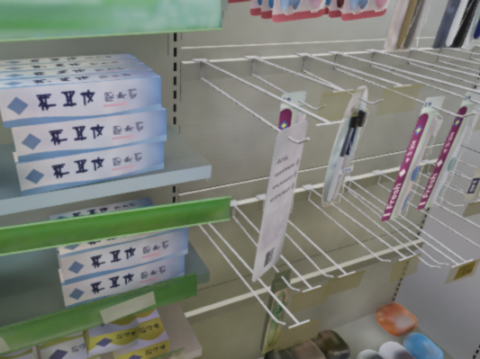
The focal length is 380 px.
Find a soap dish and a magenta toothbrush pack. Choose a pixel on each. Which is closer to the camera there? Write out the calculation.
Soap dish: at (405, 321), depth ≈ 134.4 cm
Magenta toothbrush pack: at (399, 193), depth ≈ 70.2 cm
Compare the depths: 70.2 < 134.4
Closer to the camera: magenta toothbrush pack
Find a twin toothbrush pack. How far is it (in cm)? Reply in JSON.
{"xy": [337, 158], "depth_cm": 69.0}
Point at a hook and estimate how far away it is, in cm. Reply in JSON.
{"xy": [389, 96], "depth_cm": 56.1}
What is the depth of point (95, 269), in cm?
56.8
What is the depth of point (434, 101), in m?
0.61
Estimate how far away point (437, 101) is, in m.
0.61
